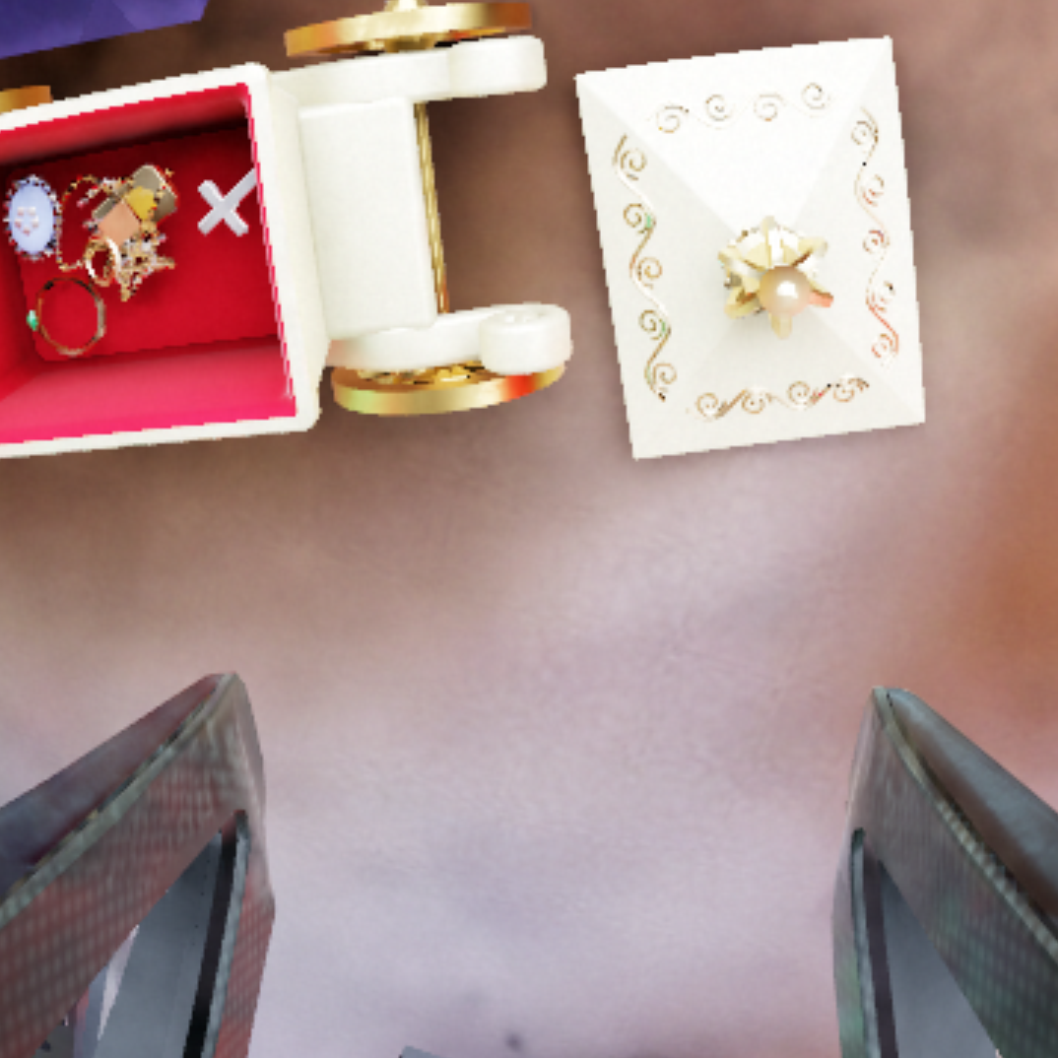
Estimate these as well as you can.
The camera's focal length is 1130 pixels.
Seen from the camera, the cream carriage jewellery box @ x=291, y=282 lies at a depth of 195mm.
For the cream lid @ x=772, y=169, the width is 75mm.
